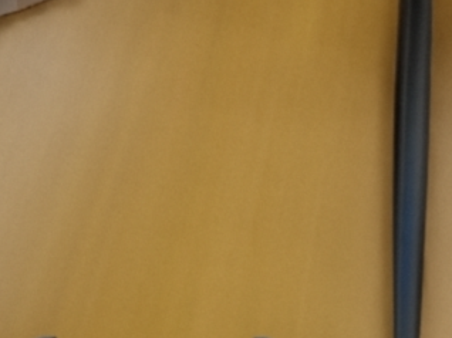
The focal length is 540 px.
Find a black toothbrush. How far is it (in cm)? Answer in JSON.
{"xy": [407, 39], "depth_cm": 18.6}
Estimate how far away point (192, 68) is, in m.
0.194
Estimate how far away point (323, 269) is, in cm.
16.6
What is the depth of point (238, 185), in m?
0.177
